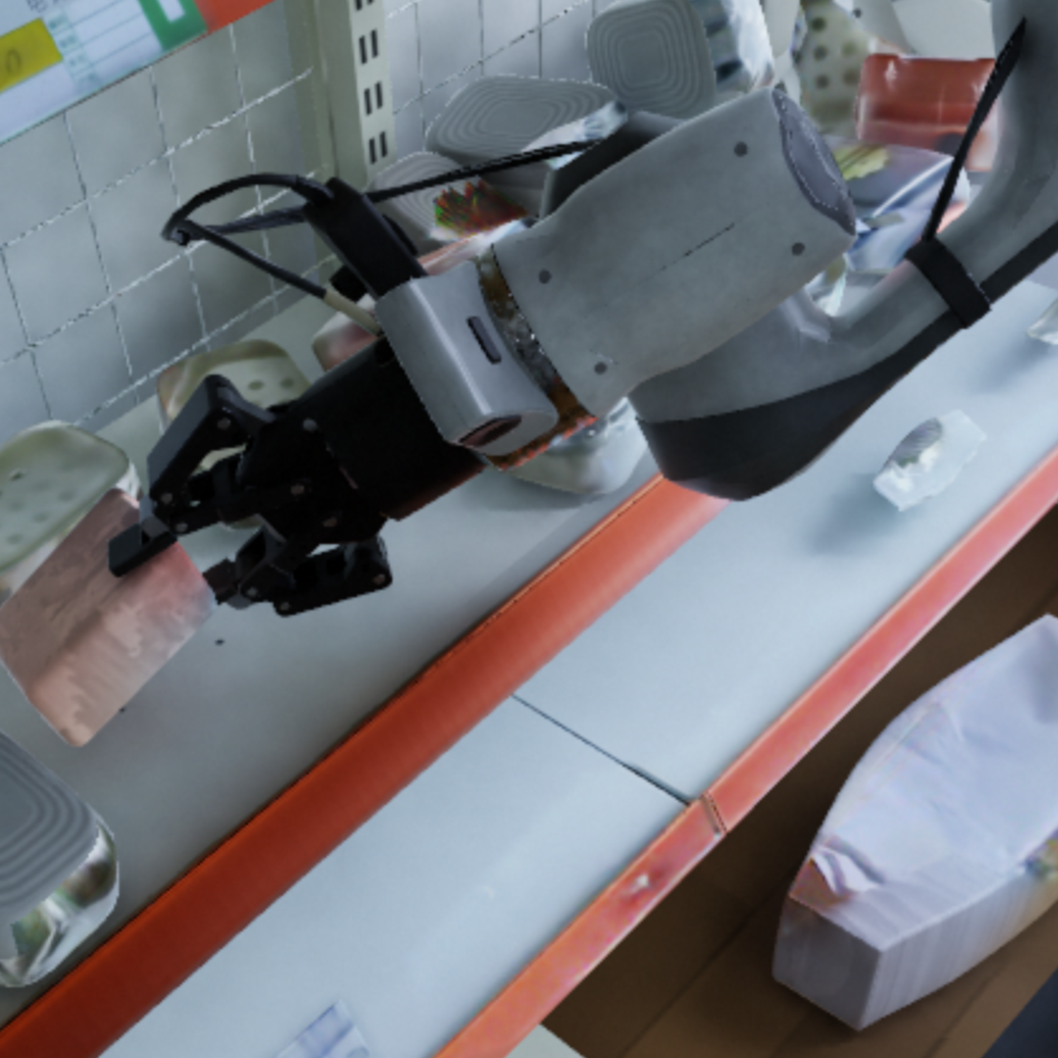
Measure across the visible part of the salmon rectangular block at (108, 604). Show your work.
True span ≈ 9.2 cm
Edge pixels: (23, 690), (161, 552)
Span in the image = √((161 − 23)² + (690 − 552)²) = 195 px
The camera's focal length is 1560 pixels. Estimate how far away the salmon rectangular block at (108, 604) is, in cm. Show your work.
Distance = focal length × true span ÷ span in the image = 1560 × 9.2 ÷ 195 = 73.6 cm
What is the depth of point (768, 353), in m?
0.697
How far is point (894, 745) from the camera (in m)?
1.736
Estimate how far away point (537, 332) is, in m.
0.629
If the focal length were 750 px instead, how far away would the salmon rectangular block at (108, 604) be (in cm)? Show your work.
Distance = focal length × true span ÷ span in the image = 750 × 9.2 ÷ 195 = 35.4 cm
